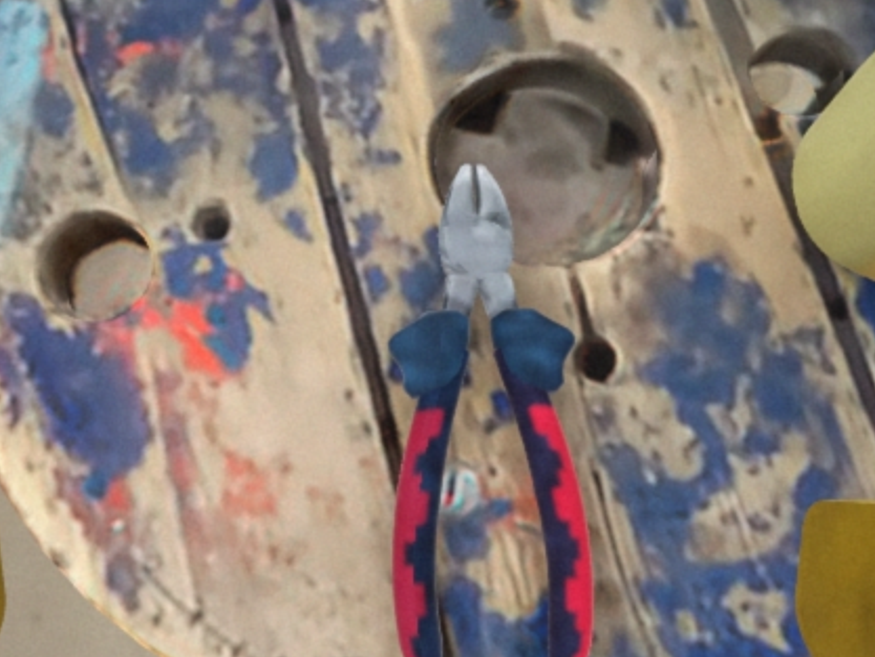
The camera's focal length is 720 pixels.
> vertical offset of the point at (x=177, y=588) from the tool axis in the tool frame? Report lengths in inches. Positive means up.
-3.4
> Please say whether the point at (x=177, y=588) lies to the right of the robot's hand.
no
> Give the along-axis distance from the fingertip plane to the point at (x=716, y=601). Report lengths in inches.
5.6
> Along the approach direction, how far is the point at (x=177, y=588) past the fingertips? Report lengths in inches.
5.6
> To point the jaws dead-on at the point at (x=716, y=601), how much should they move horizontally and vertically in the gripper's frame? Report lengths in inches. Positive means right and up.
3.8, -3.5
